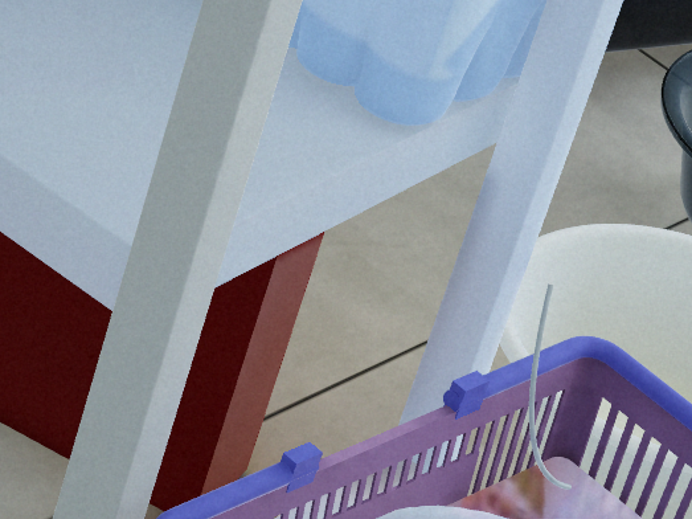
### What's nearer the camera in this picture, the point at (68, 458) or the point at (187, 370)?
The point at (187, 370).

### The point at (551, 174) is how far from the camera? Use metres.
About 2.84 m.

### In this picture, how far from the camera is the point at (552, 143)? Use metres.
About 2.82 m.

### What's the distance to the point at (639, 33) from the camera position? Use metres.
About 3.57 m.

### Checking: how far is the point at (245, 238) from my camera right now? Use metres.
About 2.64 m.

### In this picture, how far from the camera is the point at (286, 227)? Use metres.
About 2.68 m.

